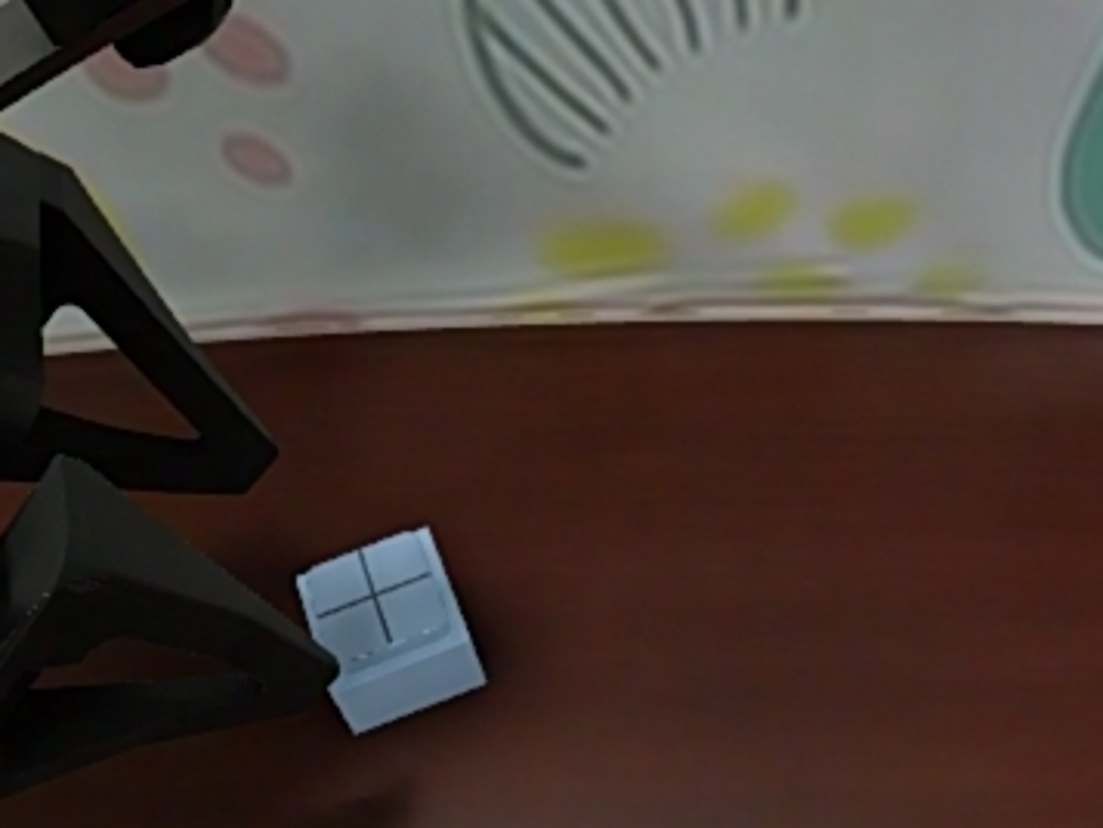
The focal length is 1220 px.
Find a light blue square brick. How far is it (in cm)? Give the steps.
Position in the image: (403, 625)
Edges: (355, 550), (417, 710)
Apparent span = √((417 − 355)² + (710 − 550)²) = 172 px
Actual span ≈ 3.7 cm
Depth = focal length × actual span ÷ apparent span = 1220 × 3.7 ÷ 172 = 26.2 cm
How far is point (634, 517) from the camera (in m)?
0.287
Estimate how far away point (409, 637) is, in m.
0.243
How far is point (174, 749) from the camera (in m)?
0.255
